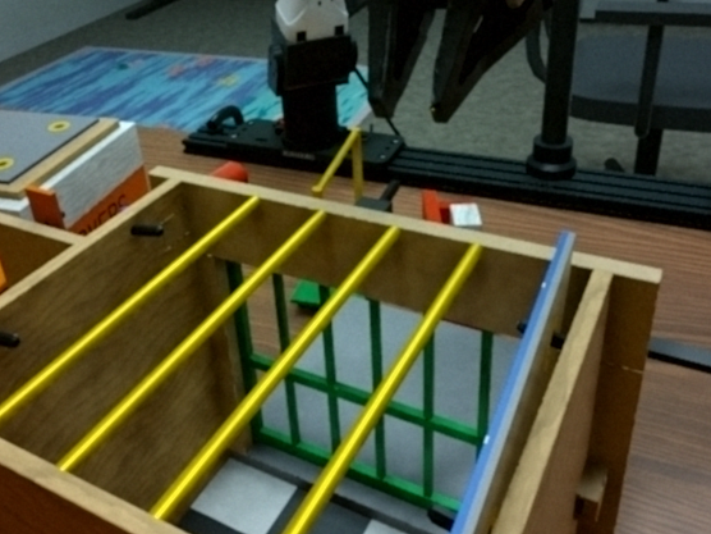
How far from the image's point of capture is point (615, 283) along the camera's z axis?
257mm

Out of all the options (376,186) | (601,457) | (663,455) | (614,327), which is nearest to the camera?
(614,327)

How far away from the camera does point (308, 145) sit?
79.0cm

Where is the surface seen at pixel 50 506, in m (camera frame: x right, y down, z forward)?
(-0.079, 0.061, 0.192)

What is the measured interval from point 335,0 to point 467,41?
1.488 ft

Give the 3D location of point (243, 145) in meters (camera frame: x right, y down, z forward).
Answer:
(-0.127, -0.139, 0.822)

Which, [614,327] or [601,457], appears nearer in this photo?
[614,327]

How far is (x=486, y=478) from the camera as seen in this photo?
6.48 inches

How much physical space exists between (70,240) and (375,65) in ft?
0.688

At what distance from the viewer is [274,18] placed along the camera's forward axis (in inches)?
28.69

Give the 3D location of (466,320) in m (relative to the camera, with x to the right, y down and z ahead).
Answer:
(0.042, 0.020, 0.294)

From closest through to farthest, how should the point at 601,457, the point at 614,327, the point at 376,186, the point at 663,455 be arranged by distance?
1. the point at 614,327
2. the point at 601,457
3. the point at 663,455
4. the point at 376,186

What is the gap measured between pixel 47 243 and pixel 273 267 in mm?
195

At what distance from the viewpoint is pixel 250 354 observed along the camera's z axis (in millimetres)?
386

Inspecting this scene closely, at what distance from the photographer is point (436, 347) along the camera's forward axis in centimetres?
48.4

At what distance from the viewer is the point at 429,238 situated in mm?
281

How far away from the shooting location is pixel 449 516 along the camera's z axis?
0.182 m

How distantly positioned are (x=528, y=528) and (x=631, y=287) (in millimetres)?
103

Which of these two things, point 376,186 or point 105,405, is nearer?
point 105,405

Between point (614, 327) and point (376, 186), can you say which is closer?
point (614, 327)

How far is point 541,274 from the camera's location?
26.8cm

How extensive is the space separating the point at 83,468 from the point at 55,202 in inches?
6.32

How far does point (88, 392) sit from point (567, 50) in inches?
21.27
